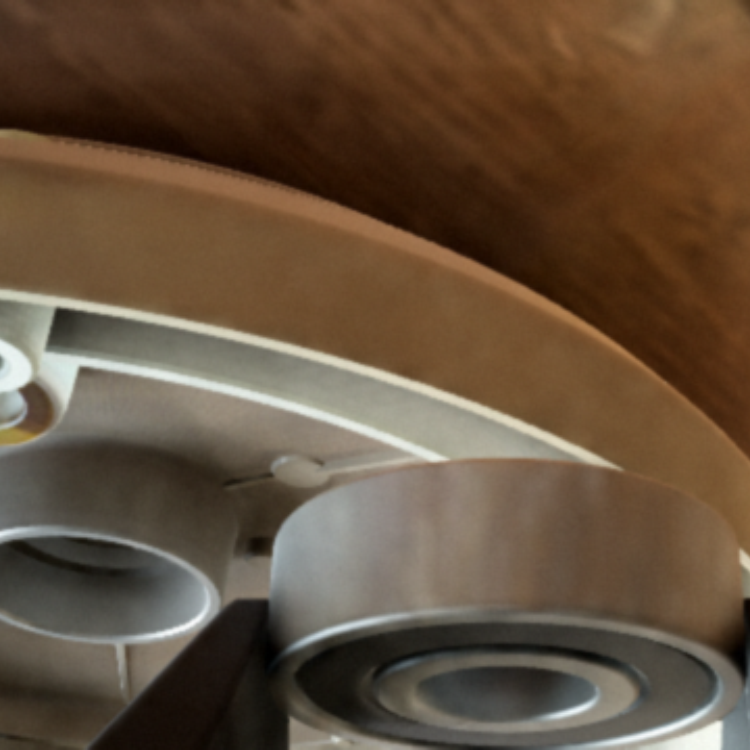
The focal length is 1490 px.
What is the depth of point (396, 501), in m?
0.09
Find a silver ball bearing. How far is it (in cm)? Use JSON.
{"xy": [432, 623], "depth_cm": 8.6}
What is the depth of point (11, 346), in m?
0.12
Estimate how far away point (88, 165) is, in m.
0.12
